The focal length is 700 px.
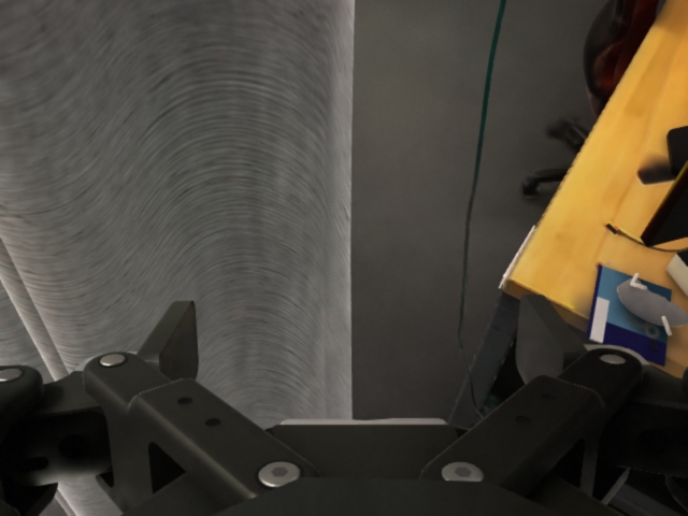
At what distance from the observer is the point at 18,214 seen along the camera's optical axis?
0.260 metres

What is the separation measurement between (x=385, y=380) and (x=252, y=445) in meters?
1.984

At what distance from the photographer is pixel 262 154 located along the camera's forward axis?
1.103 feet

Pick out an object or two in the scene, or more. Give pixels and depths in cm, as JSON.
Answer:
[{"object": "flat blue box", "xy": [648, 324], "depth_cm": 127.4}, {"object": "hanging teal cable", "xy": [483, 124], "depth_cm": 81.9}]

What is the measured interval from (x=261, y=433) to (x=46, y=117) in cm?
17.1

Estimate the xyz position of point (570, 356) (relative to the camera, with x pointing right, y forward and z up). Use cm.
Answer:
(4.8, 14.9, -2.1)

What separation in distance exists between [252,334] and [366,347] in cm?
168.0

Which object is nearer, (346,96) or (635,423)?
(635,423)

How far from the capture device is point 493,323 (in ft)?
4.731

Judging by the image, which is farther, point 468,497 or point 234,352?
point 234,352

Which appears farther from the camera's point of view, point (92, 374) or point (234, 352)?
point (234, 352)

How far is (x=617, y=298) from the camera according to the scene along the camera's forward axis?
51.38 inches

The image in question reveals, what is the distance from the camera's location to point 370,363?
82.12 inches

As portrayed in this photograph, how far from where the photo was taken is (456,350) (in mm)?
2131

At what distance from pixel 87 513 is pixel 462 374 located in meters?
1.458

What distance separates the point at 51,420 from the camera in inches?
5.22

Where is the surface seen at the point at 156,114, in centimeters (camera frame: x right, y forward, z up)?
(-8.0, 30.0, 6.1)

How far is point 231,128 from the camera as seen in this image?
32.8cm
